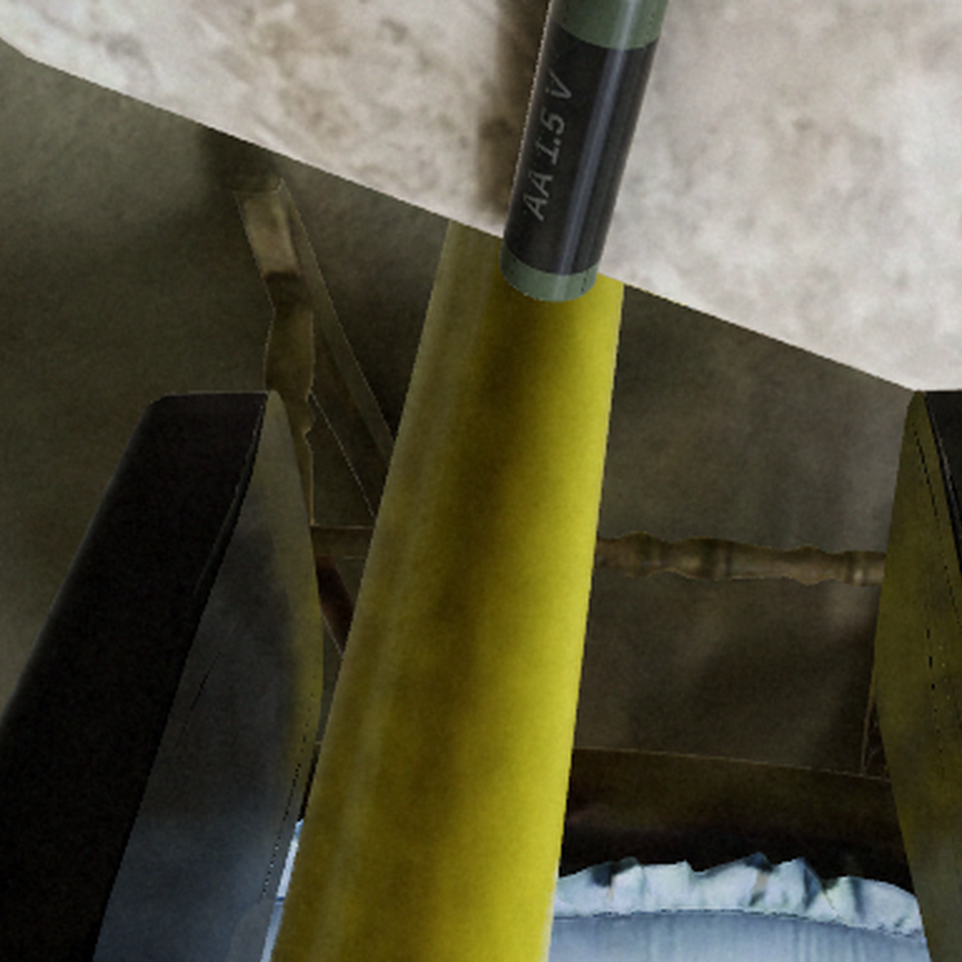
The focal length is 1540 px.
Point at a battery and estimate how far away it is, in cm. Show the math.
Pixel: (579, 56)
Opposite edges: (523, 128), (628, 156)
Apparent size = √((628 − 523)² + (156 − 128)²) = 109 px
Actual size ≈ 1.4 cm
Distance = focal length × actual size / apparent size = 1540 × 1.4 / 109 = 19.8 cm
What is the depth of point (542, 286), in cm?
21.2
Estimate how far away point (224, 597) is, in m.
0.07
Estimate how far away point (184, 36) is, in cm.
20.4
